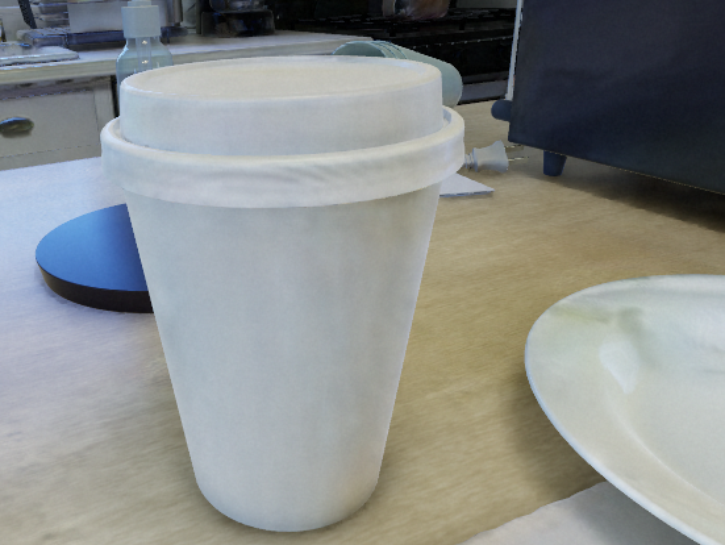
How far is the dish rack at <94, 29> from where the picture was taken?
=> 156.0 centimetres from the camera.
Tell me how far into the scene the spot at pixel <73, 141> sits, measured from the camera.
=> 137.0 centimetres from the camera.
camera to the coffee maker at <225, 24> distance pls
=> That's 177.0 centimetres.
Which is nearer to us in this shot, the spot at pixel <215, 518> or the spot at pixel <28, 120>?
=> That would be the spot at pixel <215, 518>.
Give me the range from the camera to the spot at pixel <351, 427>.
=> Depth: 17.2 centimetres.
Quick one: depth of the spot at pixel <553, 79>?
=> That's 49.1 centimetres.
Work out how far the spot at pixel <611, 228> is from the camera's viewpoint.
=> Roughly 42.8 centimetres from the viewpoint.
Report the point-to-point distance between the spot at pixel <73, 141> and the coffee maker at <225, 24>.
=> They're about 61.7 centimetres apart.
